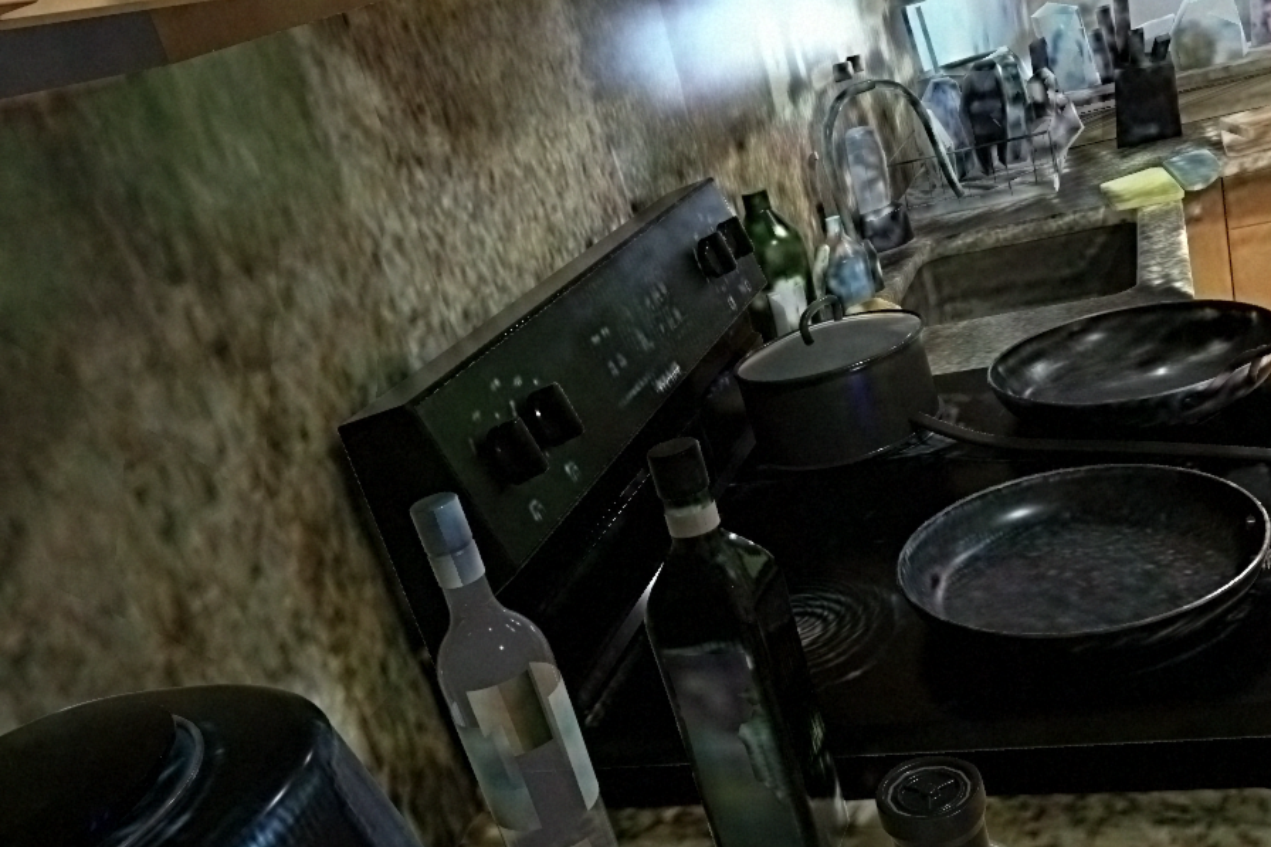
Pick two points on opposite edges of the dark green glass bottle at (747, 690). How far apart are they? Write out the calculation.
True span ≈ 9.6 cm
Opposite edges: (673, 711), (809, 674)
Apparent span = sqrt((809 - 673)^2 + (711 - 674)^2) = 141 px
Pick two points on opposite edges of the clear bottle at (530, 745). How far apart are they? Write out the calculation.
True span ≈ 7.3 cm
Opposite edges: (473, 769), (578, 727)
Apparent span = sqrt((578 - 473)^2 + (769 - 727)^2) = 113 px
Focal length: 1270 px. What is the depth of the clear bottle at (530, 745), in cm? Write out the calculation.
Distance = focal length * true span / apparent span = 1270 * 7.3 / 113 = 82.0 cm
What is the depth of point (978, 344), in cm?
178.7
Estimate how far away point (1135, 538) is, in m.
1.03
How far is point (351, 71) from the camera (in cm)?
98.4
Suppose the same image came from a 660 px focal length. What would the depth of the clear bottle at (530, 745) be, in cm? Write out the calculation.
Distance = focal length * true span / apparent span = 660 * 7.3 / 113 = 42.6 cm
